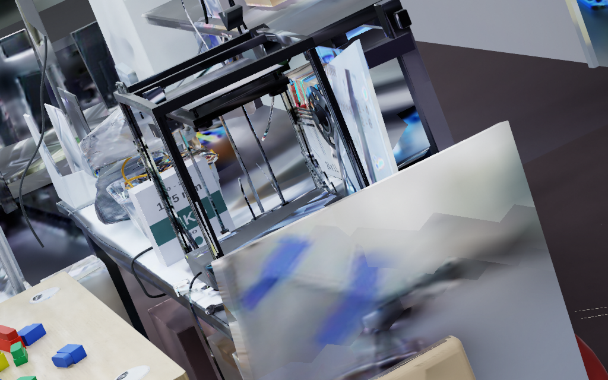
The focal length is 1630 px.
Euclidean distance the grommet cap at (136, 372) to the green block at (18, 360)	0.50 m
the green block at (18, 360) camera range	4.05 m
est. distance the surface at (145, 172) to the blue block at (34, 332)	0.58 m
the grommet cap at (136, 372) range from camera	3.68 m
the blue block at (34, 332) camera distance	4.18 m
